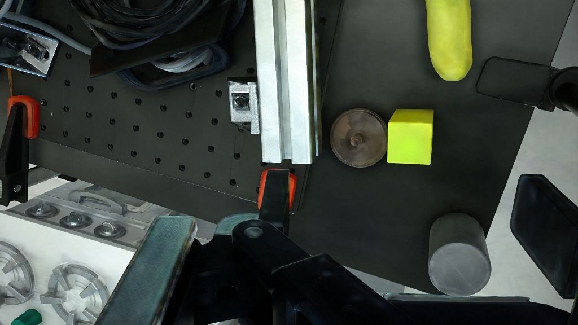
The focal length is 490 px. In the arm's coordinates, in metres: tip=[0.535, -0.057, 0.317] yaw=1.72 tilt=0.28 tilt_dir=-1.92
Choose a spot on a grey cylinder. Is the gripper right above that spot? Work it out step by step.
Grey cylinder: at (457, 273)
Where the gripper would land: (419, 89)
Offset right in the image ≈ 0.037 m
Offset up in the image ≈ -0.123 m
Image right, in the arm's axes = (cos(yaw), sin(yaw)) = (cos(1.72), sin(1.72)) = (-0.149, 0.989)
Image up, in the arm's axes = (-sin(yaw), cos(yaw)) = (-0.989, -0.149)
Move = offset right · image right + offset up · image up = 0.037 · (-0.149, 0.989) + (-0.123) · (-0.989, -0.149) = (0.116, 0.055) m
New position = tip + move = (0.535, -0.057) + (0.116, 0.055) = (0.651, -0.002) m
Distance to move = √(0.116² + 0.055²) = 0.128 m
Lined up (within 0.02 m)? 0.128 ≥ 0.02, so no
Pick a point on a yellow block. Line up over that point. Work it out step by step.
Yellow block: at (416, 128)
Where the gripper would land: (419, 89)
Offset right in the image ≈ 0.001 m
Offset up in the image ≈ -0.018 m
Image right, in the arm's axes = (cos(yaw), sin(yaw)) = (cos(1.72), sin(1.72)) = (-0.149, 0.989)
Image up, in the arm's axes = (-sin(yaw), cos(yaw)) = (-0.989, -0.149)
Move = offset right · image right + offset up · image up = 0.001 · (-0.149, 0.989) + (-0.018) · (-0.989, -0.149) = (0.018, 0.004) m
New position = tip + move = (0.535, -0.057) + (0.018, 0.004) = (0.553, -0.053) m
Distance to move = √(0.018² + 0.004²) = 0.018 m
Lined up before the move (within 0.02 m)? 0.018 < 0.02, so yes
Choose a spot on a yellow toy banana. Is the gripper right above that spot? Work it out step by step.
Yellow toy banana: at (454, 36)
Where the gripper would land: (419, 89)
Offset right in the image ≈ 0.022 m
Offset up in the image ≈ 0.042 m
Image right, in the arm's axes = (cos(yaw), sin(yaw)) = (cos(1.72), sin(1.72)) = (-0.149, 0.989)
Image up, in the arm's axes = (-sin(yaw), cos(yaw)) = (-0.989, -0.149)
Move = offset right · image right + offset up · image up = 0.022 · (-0.149, 0.989) + 0.042 · (-0.989, -0.149) = (-0.045, 0.015) m
New position = tip + move = (0.535, -0.057) + (-0.045, 0.015) = (0.490, -0.042) m
Distance to move = √((-0.045)² + 0.015²) = 0.047 m
Lined up (within 0.02 m)? 0.047 ≥ 0.02, so no
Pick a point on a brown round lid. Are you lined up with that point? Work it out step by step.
Brown round lid: at (367, 131)
Where the gripper would land: (419, 89)
Offset right in the image ≈ -0.038 m
Offset up in the image ≈ -0.034 m
Image right, in the arm's axes = (cos(yaw), sin(yaw)) = (cos(1.72), sin(1.72)) = (-0.149, 0.989)
Image up, in the arm's axes = (-sin(yaw), cos(yaw)) = (-0.989, -0.149)
Move = offset right · image right + offset up · image up = -0.038 · (-0.149, 0.989) + (-0.034) · (-0.989, -0.149) = (0.039, -0.033) m
New position = tip + move = (0.535, -0.057) + (0.039, -0.033) = (0.574, -0.090) m
Distance to move = √(0.039² + (-0.033)²) = 0.051 m
Lined up (within 0.02 m)? 0.051 ≥ 0.02, so no
